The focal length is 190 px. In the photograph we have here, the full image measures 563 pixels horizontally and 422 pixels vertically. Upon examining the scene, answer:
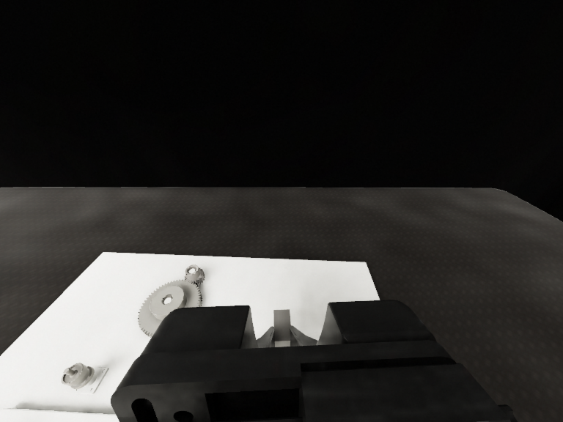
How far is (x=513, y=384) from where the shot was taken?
6.90 inches

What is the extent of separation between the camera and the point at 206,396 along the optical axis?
0.032 meters

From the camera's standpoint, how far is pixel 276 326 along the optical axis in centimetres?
13.7

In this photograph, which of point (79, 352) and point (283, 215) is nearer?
point (79, 352)

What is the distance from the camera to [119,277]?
0.251 meters

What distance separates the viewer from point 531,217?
367 mm

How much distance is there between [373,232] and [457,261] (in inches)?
4.63

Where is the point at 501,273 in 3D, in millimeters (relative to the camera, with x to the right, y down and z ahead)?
(307, 88, 268)

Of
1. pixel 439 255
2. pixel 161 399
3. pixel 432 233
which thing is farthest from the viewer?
pixel 432 233

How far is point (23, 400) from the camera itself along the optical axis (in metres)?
0.159

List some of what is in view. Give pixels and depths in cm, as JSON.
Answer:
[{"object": "small gray connector", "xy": [78, 374], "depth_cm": 15.3}, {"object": "small gray gear", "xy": [196, 279], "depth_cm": 23.8}]

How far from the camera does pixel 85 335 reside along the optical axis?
19.7 cm

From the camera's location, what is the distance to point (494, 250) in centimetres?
30.2

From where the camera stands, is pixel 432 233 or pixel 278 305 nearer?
pixel 278 305

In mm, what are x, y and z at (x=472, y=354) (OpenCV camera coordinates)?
(192, 144, 193)

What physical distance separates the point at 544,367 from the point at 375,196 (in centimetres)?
30.1

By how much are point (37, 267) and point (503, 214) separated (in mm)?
786

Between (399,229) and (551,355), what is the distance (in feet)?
0.635
